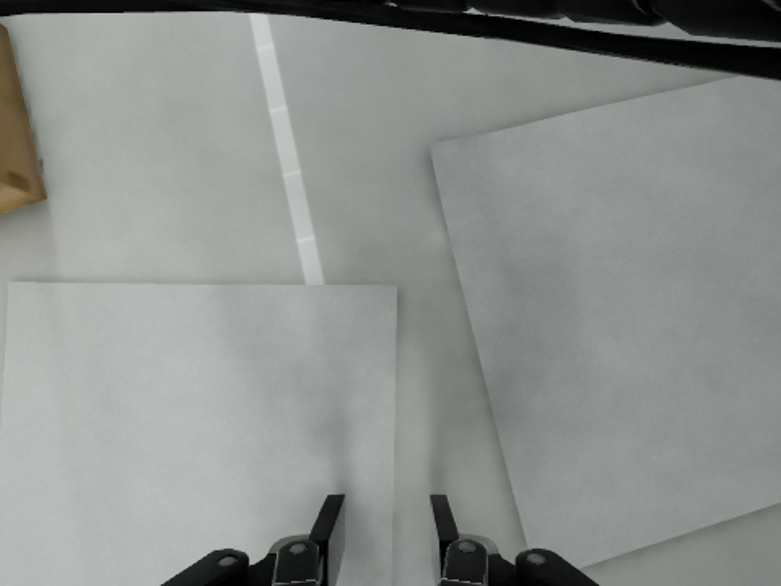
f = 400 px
1. To point the jaws dead-on at pixel (431, 318), how much should they move horizontally and vertically in the gripper's frame?
A) 20 mm left, then 81 mm down
B) 20 mm left, then 81 mm up
C) 20 mm right, then 81 mm up
D) 20 mm right, then 81 mm down
C) 20 mm right, then 81 mm up
2. I'm trying to aim at pixel (459, 393) — tell me the sideways and up/down shift.
A) 32 mm left, then 48 mm down
B) 32 mm right, then 48 mm up
C) 32 mm right, then 48 mm down
D) 32 mm left, then 48 mm up
B) 32 mm right, then 48 mm up
3. gripper pushed 30 mm where it points... still short of pixel (459, 393)?
A) No
B) Yes
A) No
4. My fingers need to get to pixel (529, 241). Left or right, up or down, forward or back, by how much each?
A) 66 mm left, then 117 mm up, then 15 mm forward
B) 66 mm right, then 117 mm down, then 15 mm forward
C) 66 mm left, then 117 mm down, then 15 mm forward
D) 66 mm right, then 117 mm up, then 15 mm forward
D) 66 mm right, then 117 mm up, then 15 mm forward
5. how far ahead along the gripper direction is pixel (431, 318)
A) 123 mm
B) 32 mm
C) 62 mm
D) 16 mm
D) 16 mm
